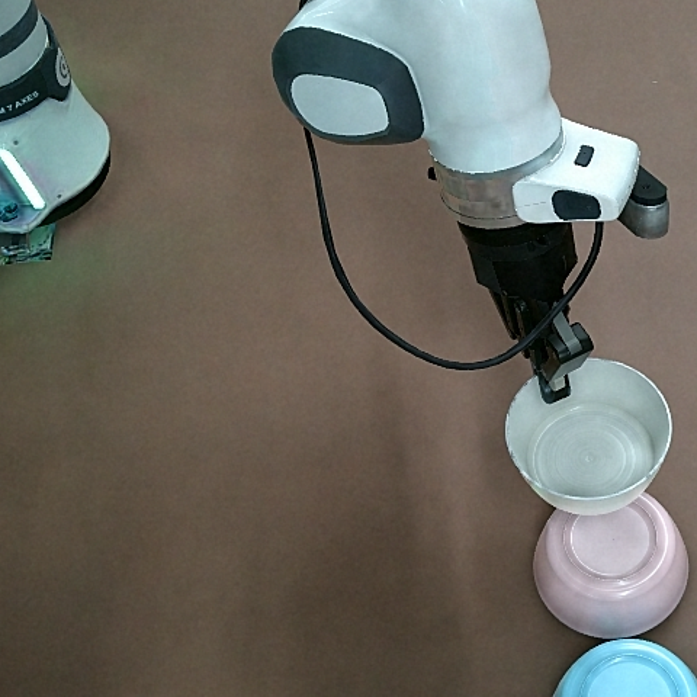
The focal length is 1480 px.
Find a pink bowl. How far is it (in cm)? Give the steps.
Position in the image: (603, 555)
Edge pixels: (535, 583), (686, 555)
Apparent size = √((686 − 535)² + (583 − 555)²) = 154 px
True size ≈ 11.6 cm
Depth = focal length × true size ÷ apparent size = 1480 × 11.6 ÷ 154 = 111.5 cm
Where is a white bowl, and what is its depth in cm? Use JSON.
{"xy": [561, 462], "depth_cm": 109.2}
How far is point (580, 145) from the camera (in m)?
0.96
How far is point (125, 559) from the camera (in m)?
1.16
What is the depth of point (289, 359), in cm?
126.6
